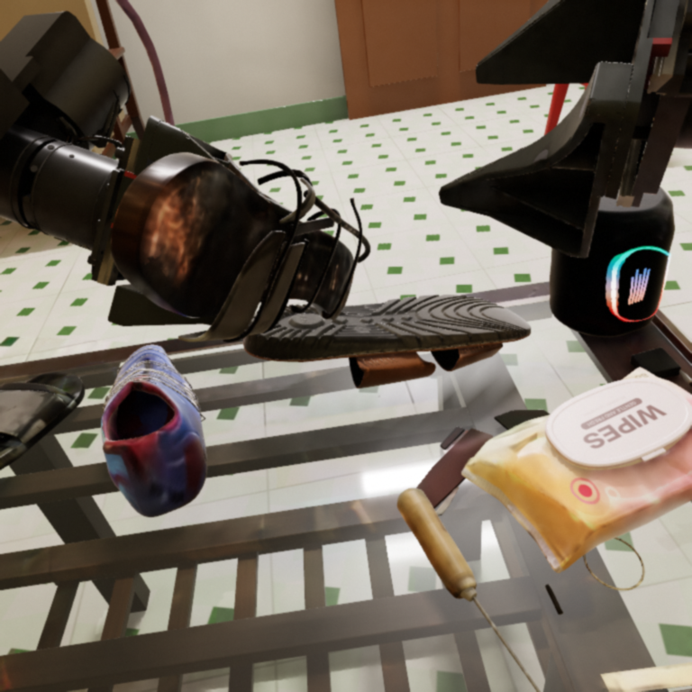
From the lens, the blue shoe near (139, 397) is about 558 mm away.
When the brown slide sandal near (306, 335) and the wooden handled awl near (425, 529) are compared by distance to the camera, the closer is the wooden handled awl.
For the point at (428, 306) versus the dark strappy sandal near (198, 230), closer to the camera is the dark strappy sandal near (198, 230).
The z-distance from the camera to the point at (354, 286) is 1535 mm.
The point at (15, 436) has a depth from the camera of 523 mm.
